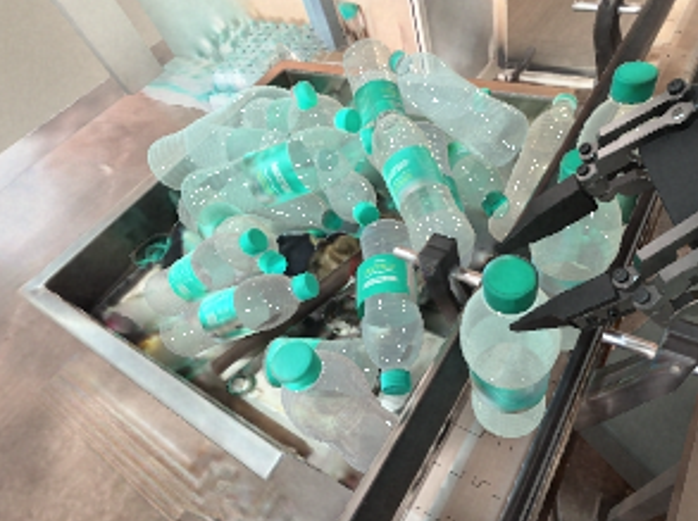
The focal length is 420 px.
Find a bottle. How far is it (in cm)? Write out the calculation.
Location: (268, 172)
Edges: (183, 203), (361, 143)
Size in the image = sqrt((361 - 183)^2 + (203 - 143)^2) = 188 px
Real size: about 24.3 cm
Distance = focal length * real size / size in the image = 420 * 24.3 / 188 = 54.3 cm
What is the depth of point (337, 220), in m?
0.607
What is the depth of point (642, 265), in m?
0.166
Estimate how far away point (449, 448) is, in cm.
38.8
